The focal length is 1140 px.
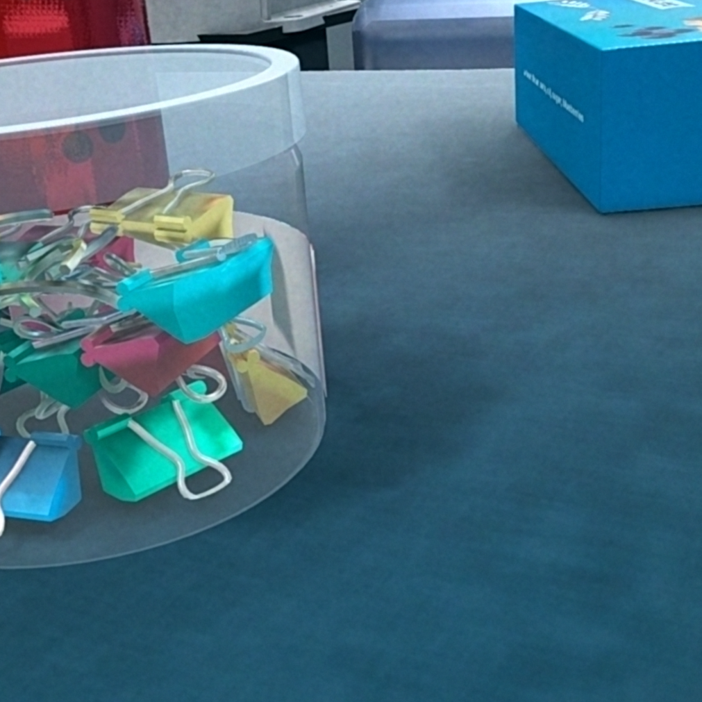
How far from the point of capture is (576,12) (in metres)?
0.440

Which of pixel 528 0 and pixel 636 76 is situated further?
pixel 528 0

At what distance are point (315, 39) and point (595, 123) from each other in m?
0.664

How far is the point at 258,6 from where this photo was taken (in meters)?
0.914

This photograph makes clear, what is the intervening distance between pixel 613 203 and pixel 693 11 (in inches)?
3.86

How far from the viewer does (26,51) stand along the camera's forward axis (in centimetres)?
27.4

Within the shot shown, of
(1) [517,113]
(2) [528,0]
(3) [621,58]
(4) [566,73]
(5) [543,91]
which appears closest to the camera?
(3) [621,58]

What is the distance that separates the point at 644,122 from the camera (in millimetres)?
352

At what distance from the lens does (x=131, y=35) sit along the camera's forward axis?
289 millimetres

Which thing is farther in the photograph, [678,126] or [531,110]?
[531,110]

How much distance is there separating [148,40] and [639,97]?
149 mm

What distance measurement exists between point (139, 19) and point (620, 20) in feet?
0.617

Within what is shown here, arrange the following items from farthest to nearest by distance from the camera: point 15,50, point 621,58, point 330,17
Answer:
1. point 330,17
2. point 621,58
3. point 15,50

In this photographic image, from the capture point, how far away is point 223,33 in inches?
35.37

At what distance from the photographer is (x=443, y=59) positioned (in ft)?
2.786

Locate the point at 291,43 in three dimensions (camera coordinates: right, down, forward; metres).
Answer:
(-0.050, -0.256, 0.956)

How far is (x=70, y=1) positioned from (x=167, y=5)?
0.670 metres

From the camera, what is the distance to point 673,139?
0.354 m

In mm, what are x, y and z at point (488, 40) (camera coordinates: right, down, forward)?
(98, -222, 828)

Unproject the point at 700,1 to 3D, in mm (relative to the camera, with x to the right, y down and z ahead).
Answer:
(131, -131, 438)

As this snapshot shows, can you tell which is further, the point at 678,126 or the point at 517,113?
the point at 517,113

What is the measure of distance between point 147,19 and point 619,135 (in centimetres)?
14.7

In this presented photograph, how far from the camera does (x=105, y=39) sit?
0.282m
